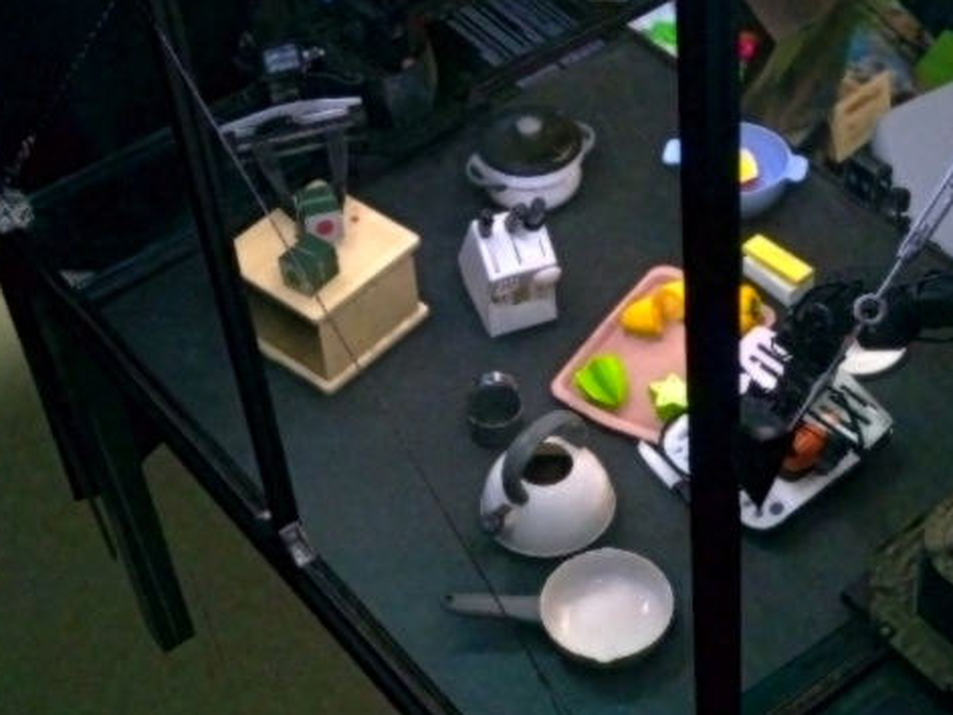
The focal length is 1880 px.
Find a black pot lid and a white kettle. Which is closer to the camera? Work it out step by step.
Black pot lid: at (542, 150), depth ~ 202.8 cm
White kettle: at (521, 507), depth ~ 169.9 cm
Compare the depths: 169.9 < 202.8
Answer: white kettle
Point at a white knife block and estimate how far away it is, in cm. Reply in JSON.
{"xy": [521, 257], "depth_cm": 185.5}
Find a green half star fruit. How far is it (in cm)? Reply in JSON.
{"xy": [610, 380], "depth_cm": 183.5}
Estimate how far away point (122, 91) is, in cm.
216.1
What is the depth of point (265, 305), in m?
1.88
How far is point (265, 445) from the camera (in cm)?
162.9
